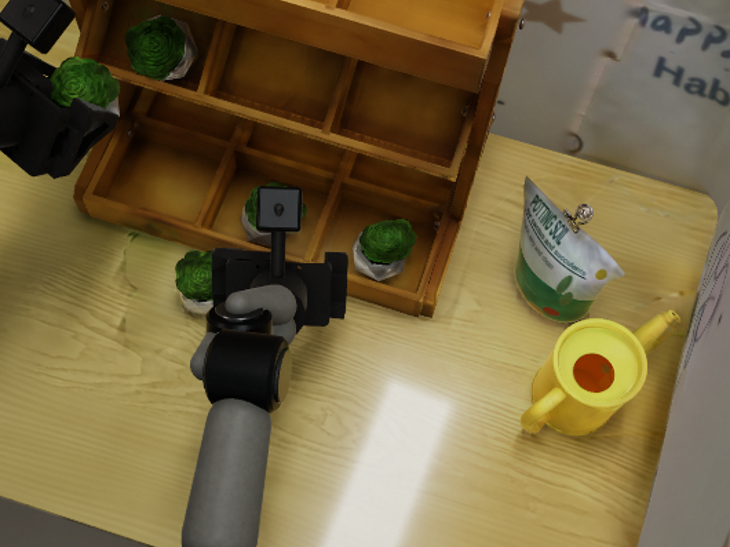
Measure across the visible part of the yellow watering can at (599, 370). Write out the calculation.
Physical size ≈ 9.3 cm
Endpoints: (556, 343), (636, 393)
Apparent size = sqrt((636 - 556)^2 + (393 - 343)^2) = 94 px
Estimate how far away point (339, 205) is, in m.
1.20
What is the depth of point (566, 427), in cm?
108.3
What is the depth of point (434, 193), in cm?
120.5
